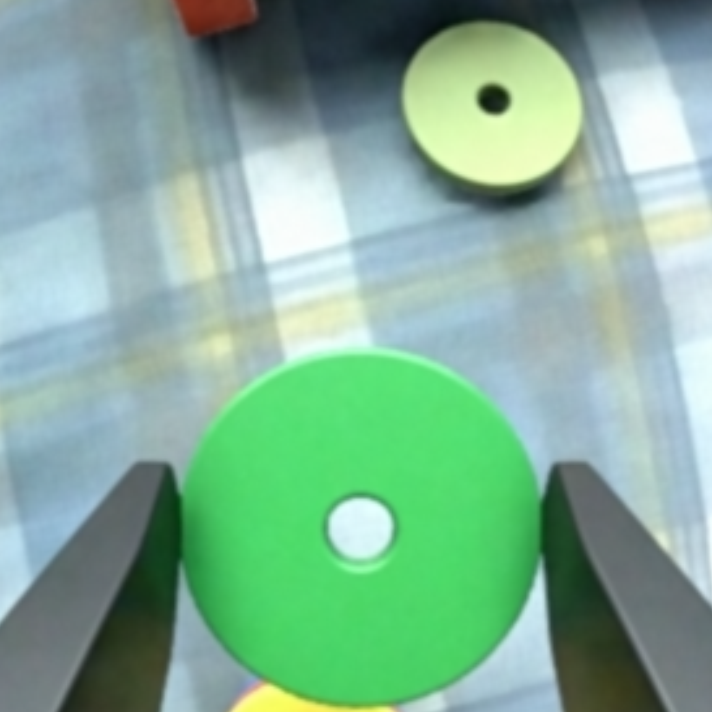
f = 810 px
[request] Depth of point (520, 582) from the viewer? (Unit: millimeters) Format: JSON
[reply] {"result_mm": 91}
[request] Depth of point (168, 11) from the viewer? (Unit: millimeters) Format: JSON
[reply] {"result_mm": 193}
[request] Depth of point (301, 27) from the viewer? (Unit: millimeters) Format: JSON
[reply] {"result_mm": 192}
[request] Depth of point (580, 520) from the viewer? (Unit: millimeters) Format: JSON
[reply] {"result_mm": 77}
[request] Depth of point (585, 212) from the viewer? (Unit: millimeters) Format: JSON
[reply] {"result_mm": 186}
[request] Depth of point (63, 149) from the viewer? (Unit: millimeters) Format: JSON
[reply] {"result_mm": 188}
